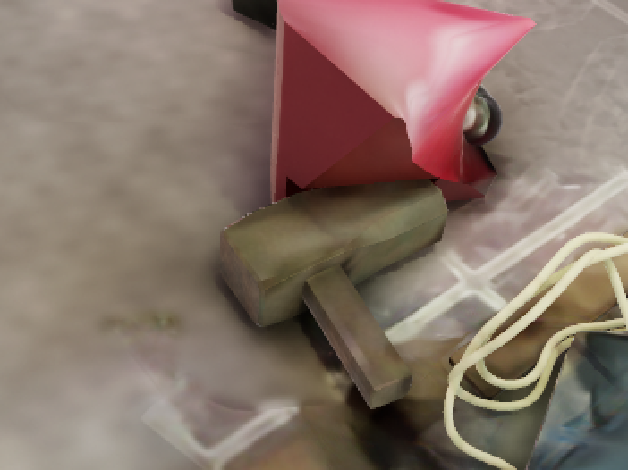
**Give me the depth of the cream cord at pixel [560, 279].**
41.9 centimetres

**Give me the depth of the point at [589, 426].**
44.6 centimetres

**Give me the depth of the point at [396, 145].**
44.3 centimetres

**Give me the depth of the point at [407, 149].**
44.9 centimetres

